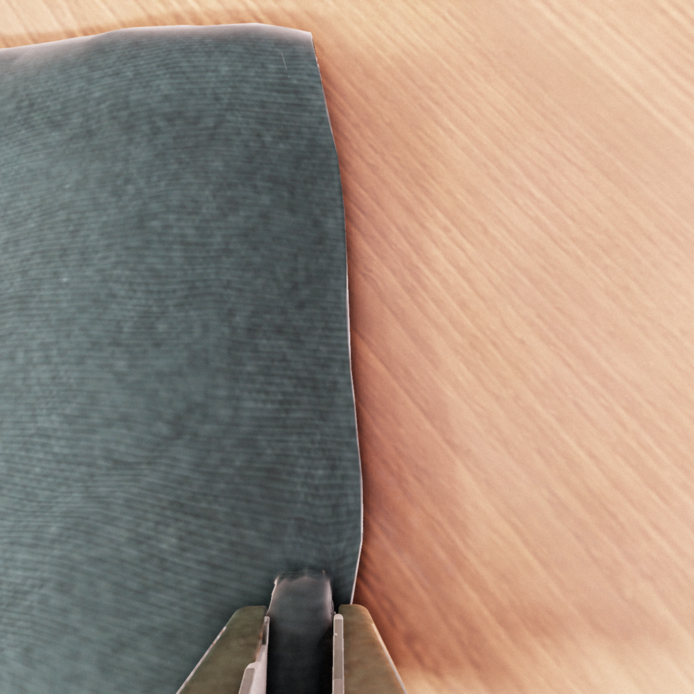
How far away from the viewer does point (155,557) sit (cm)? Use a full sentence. The depth of point (155,557) is 9.4 cm.
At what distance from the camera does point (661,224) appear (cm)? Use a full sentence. The depth at point (661,224) is 11.0 cm.
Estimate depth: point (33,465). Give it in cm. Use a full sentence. The image puts point (33,465) at a depth of 10.1 cm.
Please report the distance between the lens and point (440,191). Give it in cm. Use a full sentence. In camera coordinates, point (440,191) has a depth of 11.7 cm.
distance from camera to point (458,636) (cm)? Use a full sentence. The z-distance from the camera to point (458,636) is 9.9 cm.
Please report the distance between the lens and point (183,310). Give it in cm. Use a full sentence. The range from the camera to point (183,310) is 10.3 cm.
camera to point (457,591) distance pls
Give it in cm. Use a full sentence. In camera coordinates, point (457,591) has a depth of 10.0 cm.
